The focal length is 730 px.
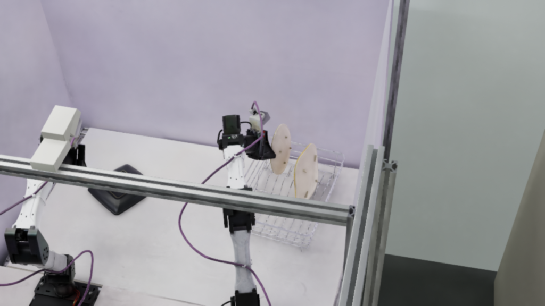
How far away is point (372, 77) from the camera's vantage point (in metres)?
2.457

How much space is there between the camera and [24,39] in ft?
8.165

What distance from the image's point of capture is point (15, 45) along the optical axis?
2.433 m

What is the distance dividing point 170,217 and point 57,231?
39.9 centimetres

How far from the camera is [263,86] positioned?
259.9 centimetres

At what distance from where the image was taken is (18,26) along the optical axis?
2.442 m

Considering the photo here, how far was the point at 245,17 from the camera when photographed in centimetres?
240.2

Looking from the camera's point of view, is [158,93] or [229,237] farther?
[158,93]

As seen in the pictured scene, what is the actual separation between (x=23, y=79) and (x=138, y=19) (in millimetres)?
448

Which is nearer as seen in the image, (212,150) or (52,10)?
(52,10)

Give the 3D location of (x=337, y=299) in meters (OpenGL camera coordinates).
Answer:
(0.212, -0.478, -2.369)

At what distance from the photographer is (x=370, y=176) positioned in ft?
3.945

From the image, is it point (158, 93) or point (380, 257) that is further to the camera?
point (158, 93)

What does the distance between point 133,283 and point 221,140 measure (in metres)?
0.578

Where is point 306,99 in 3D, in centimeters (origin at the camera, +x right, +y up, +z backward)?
(12.2, 19.0, -259.4)

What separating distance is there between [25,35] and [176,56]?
0.516m

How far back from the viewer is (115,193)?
2.661 metres
